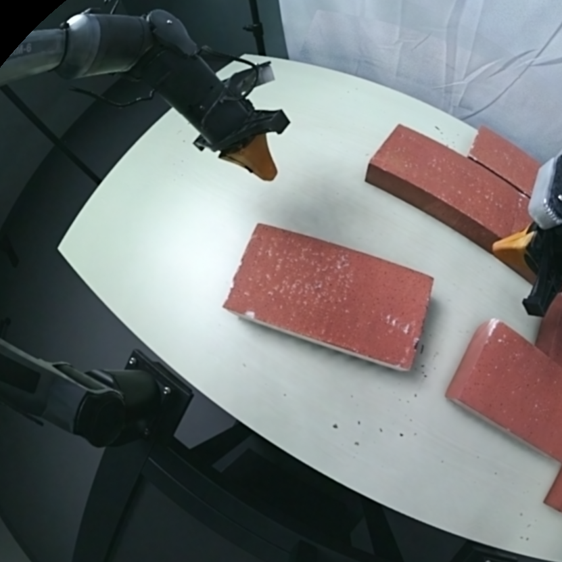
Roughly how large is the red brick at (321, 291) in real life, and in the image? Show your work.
Real size ~ 23.5 cm
Edges: (239, 264), (422, 325)
Size in the image = sqrt((422 - 239)**2 + (325 - 264)**2) = 193 px
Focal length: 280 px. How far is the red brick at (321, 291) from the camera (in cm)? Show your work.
Depth = focal length * real size / size in the image = 280 * 23.5 / 193 = 34.1 cm
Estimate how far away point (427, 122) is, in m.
0.445
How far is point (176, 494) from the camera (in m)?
0.322
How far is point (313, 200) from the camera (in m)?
0.409
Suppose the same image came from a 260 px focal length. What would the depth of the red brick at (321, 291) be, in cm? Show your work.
Depth = focal length * real size / size in the image = 260 * 23.5 / 193 = 31.7 cm
